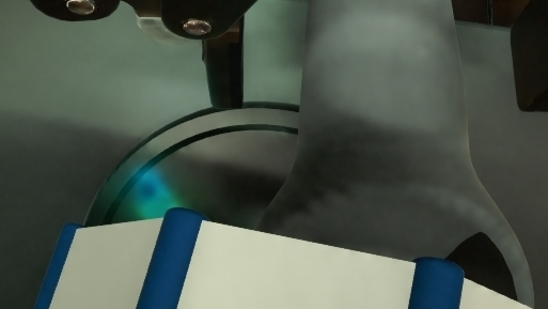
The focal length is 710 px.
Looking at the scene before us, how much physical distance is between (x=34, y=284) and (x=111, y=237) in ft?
0.470

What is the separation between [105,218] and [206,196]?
32mm

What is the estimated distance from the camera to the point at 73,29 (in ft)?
0.686

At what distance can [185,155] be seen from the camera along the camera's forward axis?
0.207 meters

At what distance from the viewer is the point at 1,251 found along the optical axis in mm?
224

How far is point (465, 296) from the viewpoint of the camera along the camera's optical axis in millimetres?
80

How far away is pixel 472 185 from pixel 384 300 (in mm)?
57

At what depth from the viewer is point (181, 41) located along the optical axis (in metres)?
0.134

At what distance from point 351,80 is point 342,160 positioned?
0.020 m

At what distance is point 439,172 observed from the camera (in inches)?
4.97

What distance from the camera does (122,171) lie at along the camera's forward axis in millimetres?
207

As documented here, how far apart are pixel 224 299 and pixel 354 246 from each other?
4.7 centimetres

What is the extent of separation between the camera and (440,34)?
5.82 inches

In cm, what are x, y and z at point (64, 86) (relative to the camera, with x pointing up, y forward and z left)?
(2.1, 21.2, 6.4)

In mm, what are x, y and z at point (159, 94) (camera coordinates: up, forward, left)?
(18, 210, 34)

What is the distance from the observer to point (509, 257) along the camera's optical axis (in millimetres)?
124

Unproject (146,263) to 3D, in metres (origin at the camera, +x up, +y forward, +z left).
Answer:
(-0.013, 0.086, 0.016)
